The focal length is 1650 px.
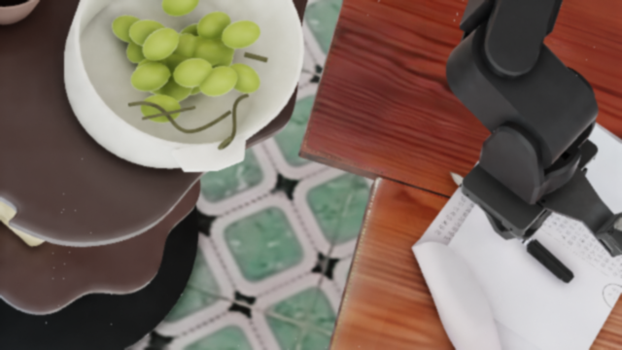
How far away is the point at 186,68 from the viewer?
121.1cm

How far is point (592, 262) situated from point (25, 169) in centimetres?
51.1

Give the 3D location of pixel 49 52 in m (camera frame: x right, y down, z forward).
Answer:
(-0.202, -0.094, 1.270)

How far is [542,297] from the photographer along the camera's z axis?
56.04 inches

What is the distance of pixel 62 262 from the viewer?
167.7 cm

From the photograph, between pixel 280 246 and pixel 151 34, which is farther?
pixel 280 246

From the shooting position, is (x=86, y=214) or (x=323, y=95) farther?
(x=323, y=95)

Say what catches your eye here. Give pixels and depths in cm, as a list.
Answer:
- black pen (555, 267): 142.2 cm

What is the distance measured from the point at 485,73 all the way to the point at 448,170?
0.238 metres

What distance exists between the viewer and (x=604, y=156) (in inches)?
58.05

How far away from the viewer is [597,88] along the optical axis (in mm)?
1502

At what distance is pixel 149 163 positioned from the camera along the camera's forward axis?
1.237 m

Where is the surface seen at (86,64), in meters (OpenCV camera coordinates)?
(-0.172, -0.085, 1.266)

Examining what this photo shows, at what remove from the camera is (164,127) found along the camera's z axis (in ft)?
4.139

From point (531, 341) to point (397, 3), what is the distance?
329mm

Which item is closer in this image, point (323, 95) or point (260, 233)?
point (323, 95)

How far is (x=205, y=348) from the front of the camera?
186.9 cm

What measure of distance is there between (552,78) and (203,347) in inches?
29.59
